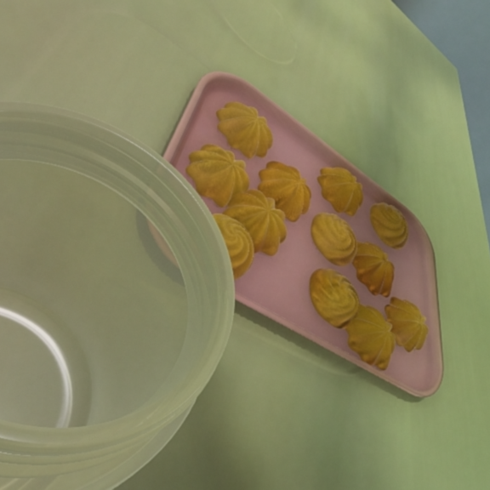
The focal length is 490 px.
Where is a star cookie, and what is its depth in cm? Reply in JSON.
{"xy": [225, 173], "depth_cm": 28.3}
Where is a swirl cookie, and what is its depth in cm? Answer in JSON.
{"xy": [333, 246], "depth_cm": 33.1}
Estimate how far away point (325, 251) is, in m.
0.330
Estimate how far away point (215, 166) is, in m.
0.282
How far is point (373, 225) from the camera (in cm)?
39.1
